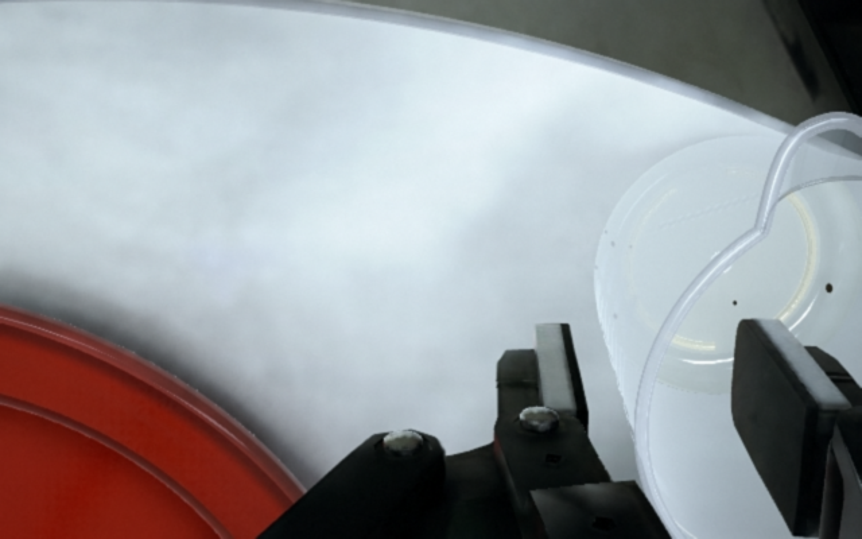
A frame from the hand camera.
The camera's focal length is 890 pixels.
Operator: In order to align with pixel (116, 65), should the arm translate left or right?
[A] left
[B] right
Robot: [A] left
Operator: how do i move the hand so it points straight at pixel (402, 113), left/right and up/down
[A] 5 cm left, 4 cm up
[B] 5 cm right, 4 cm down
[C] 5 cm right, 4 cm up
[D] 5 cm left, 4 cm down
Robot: [A] 5 cm left, 4 cm up
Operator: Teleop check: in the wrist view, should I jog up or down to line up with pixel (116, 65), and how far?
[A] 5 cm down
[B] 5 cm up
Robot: [B] 5 cm up
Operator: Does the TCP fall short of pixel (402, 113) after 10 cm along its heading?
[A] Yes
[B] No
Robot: [B] No
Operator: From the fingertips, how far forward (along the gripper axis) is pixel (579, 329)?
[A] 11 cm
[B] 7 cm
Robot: [B] 7 cm
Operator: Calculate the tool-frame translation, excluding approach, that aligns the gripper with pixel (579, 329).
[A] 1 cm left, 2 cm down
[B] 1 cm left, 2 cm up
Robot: [A] 1 cm left, 2 cm down
